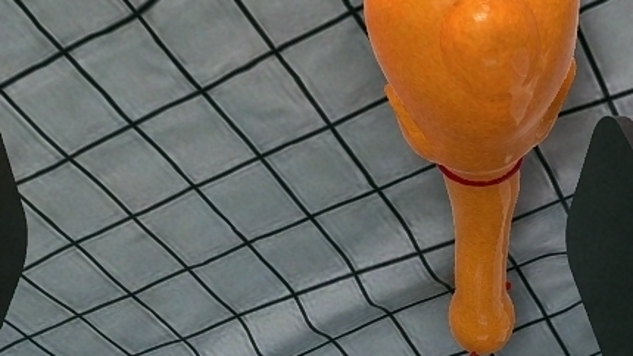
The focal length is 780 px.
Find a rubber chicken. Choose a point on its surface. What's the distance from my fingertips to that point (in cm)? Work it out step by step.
Where the fingertips would meet: pixel (297, 182), depth: about 8.6 cm
Rubber chicken: pixel (465, 77), depth: about 25.9 cm
Forward = object depth - fingertip depth = 25.9 - 8.6 = 17.3 cm
Right of the fingertips: about 5.7 cm
Down from the fingertips: about -1.8 cm
Distance = sqrt(forward^2 + right^2 + down^2) = sqrt(17.3^2 + 5.7^2 + (-1.8)^2) = 18.3 cm
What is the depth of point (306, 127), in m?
0.36
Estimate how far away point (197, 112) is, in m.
0.35
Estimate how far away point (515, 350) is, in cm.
45.5
